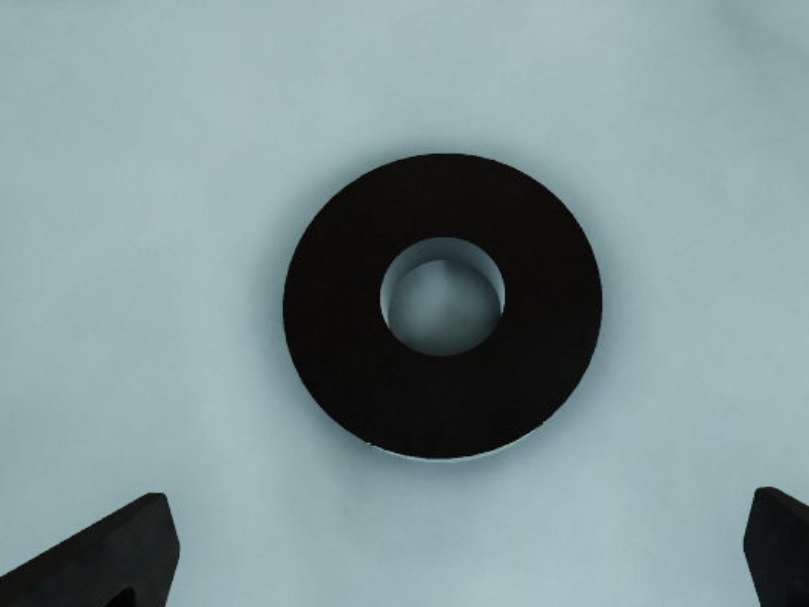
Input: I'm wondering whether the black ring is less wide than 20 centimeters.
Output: yes
